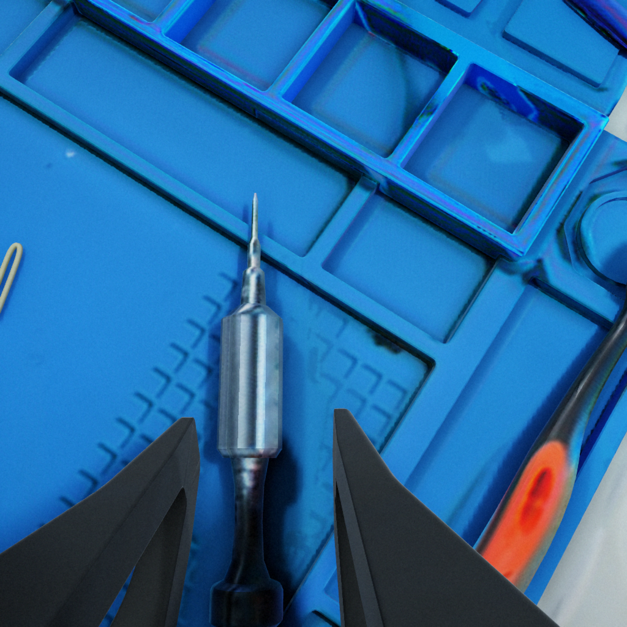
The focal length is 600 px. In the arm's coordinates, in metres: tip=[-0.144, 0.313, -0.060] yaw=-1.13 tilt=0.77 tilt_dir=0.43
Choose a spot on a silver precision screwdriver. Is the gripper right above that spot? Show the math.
Silver precision screwdriver: at (240, 412)
Going straight down, the gripper lands at: (268, 437)
Gap right in the picture ≈ -0.006 m
Gap up in the picture ≈ 0.005 m
Picture right, in the arm's axes = (cos(yaw), sin(yaw)) = (cos(-1.13), sin(-1.13)) = (0.427, -0.904)
Picture up, in the arm's axes = (-sin(yaw), cos(yaw)) = (0.904, 0.427)
Move = gap right × picture right + gap up × picture up = -0.006 × (0.427, -0.904) + 0.005 × (0.904, 0.427) = (0.002, 0.008) m
Target = tip + move = (-0.144, 0.313) + (0.002, 0.008) = (-0.142, 0.321) m
Length of the move = √(0.002² + 0.008²) = 0.008 m
Lined up (within 0.02 m)? 0.008 < 0.02, so yes
